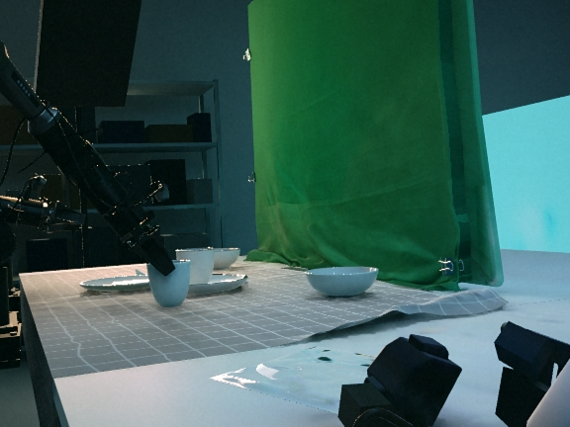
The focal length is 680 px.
(1) Say whether the clear plastic bag at (319, 382) is located less than 84 cm from the camera that shot this.
(a) Yes
(b) No
Solution: (a)
(2) Under 200 cm from the camera, the plain white plate at (137, 285)?
(a) No
(b) Yes
Solution: (b)
(3) Depth comparison between pixel (317, 164) and pixel (465, 2): which is farther?
(a) pixel (317, 164)
(b) pixel (465, 2)
Solution: (a)
